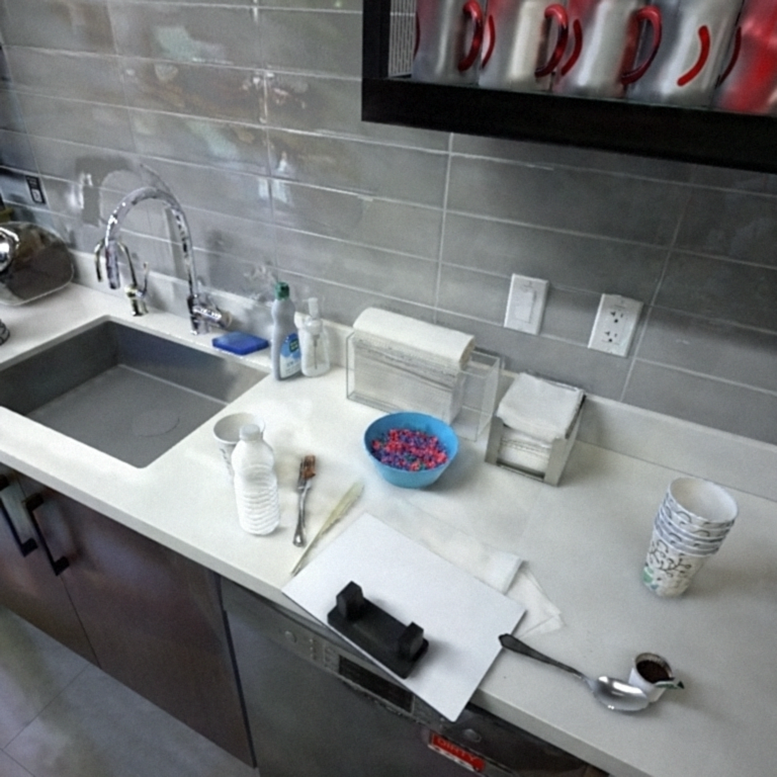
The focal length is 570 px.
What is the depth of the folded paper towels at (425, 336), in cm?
120.1
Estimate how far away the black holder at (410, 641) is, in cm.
75.1
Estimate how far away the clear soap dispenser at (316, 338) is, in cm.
135.9
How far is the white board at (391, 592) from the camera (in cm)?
84.4
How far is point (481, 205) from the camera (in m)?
1.042
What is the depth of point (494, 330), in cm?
115.5
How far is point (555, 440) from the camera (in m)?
0.996
